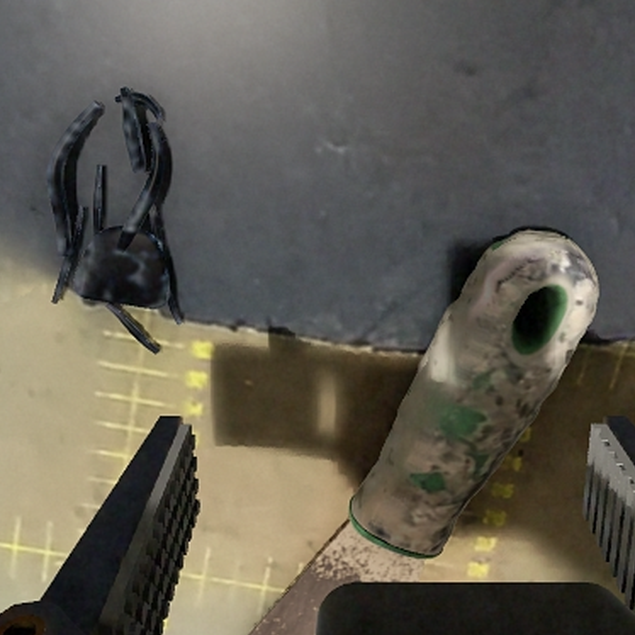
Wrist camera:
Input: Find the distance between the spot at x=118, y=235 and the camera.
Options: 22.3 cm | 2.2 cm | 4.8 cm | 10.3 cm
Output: 22.3 cm
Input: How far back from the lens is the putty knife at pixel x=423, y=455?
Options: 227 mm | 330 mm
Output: 227 mm
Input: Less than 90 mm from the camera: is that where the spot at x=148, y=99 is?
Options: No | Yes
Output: No
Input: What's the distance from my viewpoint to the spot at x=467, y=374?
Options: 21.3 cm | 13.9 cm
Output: 21.3 cm
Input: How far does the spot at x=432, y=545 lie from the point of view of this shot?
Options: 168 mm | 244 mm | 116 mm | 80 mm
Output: 244 mm
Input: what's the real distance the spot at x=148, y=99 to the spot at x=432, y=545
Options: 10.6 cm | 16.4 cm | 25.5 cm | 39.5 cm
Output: 16.4 cm
